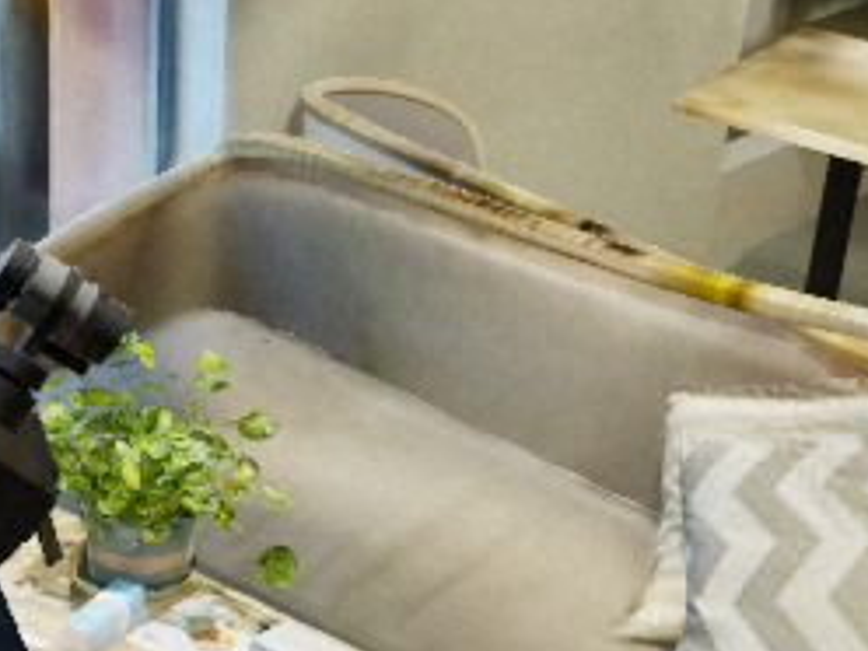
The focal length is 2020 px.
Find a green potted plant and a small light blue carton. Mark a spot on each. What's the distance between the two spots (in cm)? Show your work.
Green potted plant: pixel (155, 554), depth: about 241.9 cm
Small light blue carton: pixel (78, 635), depth: about 232.4 cm
Offset across the image: about 12.1 cm
Depth offset = 241.9 - 232.4 = 9.5 cm
Total distance = sqrt(offset across the image^2 + depth offset^2) = sqrt(12.1^2 + 9.5^2) = 15.4 cm
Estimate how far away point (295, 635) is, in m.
2.22
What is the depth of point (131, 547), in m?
2.40
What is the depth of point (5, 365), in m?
1.96
